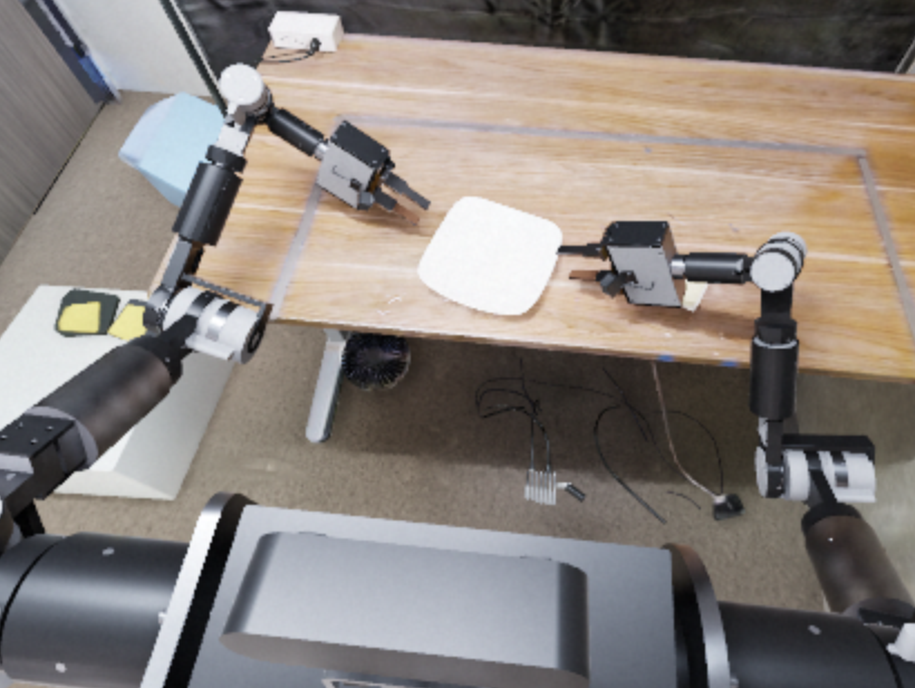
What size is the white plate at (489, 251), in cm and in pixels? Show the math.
Actual size: about 21.1 cm
Opposite edges: (433, 238), (548, 276)
Apparent size = sqrt((548 - 433)^2 + (276 - 238)^2) = 121 px
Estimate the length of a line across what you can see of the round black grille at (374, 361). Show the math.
Actual size: about 21.3 cm
Opposite edges: (341, 358), (407, 365)
Apparent size = sqrt((407 - 341)^2 + (365 - 358)^2) = 66 px
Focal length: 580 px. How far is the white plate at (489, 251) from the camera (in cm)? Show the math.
Depth = focal length * actual size / apparent size = 580 * 21.1 / 121 = 101.1 cm
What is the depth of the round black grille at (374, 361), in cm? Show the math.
Depth = focal length * actual size / apparent size = 580 * 21.3 / 66 = 187.2 cm
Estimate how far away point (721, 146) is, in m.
1.147
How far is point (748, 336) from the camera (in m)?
0.930
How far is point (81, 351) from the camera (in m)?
1.503
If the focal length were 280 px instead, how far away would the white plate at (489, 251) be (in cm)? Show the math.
Depth = focal length * actual size / apparent size = 280 * 21.1 / 121 = 48.8 cm
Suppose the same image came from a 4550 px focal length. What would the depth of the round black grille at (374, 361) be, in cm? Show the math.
Depth = focal length * actual size / apparent size = 4550 * 21.3 / 66 = 1468.4 cm
